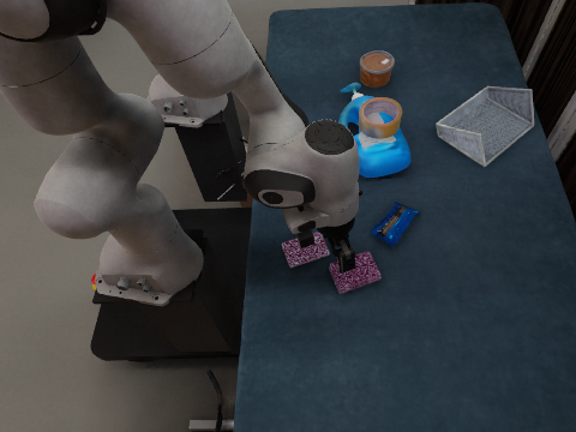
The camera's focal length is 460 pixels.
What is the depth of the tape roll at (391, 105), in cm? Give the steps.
Real size ≈ 9.5 cm
Opposite edges: (358, 118), (400, 118)
Size in pixels = 400 - 358 = 42 px
Depth = focal length * real size / size in pixels = 460 * 9.5 / 42 = 104.0 cm
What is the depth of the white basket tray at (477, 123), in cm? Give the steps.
Real size ≈ 22.6 cm
Opposite edges: (456, 148), (528, 88)
Size in pixels = sqrt((528 - 456)^2 + (148 - 88)^2) = 94 px
Depth = focal length * real size / size in pixels = 460 * 22.6 / 94 = 110.6 cm
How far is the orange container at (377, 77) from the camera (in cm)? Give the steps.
Real size ≈ 8.1 cm
Opposite edges: (360, 76), (389, 79)
Size in pixels = sqrt((389 - 360)^2 + (79 - 76)^2) = 29 px
Depth = focal length * real size / size in pixels = 460 * 8.1 / 29 = 128.5 cm
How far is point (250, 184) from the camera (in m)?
0.69
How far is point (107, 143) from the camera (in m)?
0.67
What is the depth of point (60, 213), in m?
0.62
